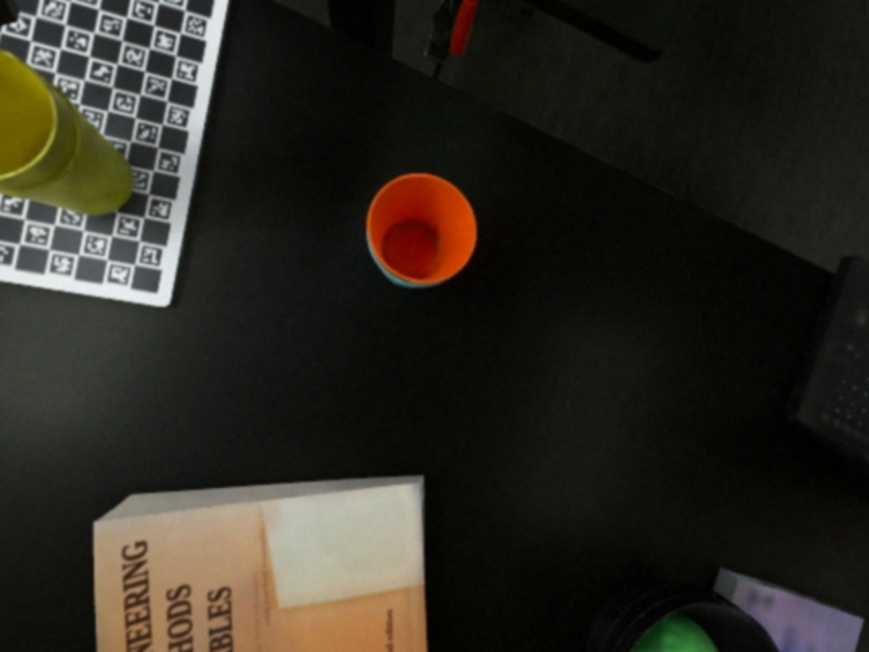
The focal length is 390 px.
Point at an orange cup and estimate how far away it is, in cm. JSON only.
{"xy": [402, 232], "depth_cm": 35.5}
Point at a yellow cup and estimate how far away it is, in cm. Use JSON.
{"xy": [102, 187], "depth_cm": 28.7}
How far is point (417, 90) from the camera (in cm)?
38.1
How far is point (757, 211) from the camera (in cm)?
137.2
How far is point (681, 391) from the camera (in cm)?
44.1
